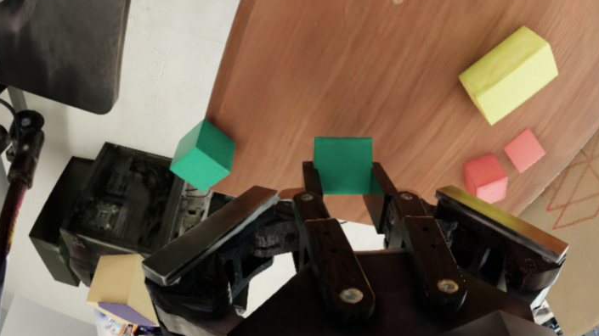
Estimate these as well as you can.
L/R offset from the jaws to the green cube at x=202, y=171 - 8.1 cm to the left
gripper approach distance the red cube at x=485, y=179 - 4.4 cm
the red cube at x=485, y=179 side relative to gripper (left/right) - right
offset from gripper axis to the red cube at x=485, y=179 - 12.7 cm to the right; 2.7 cm down
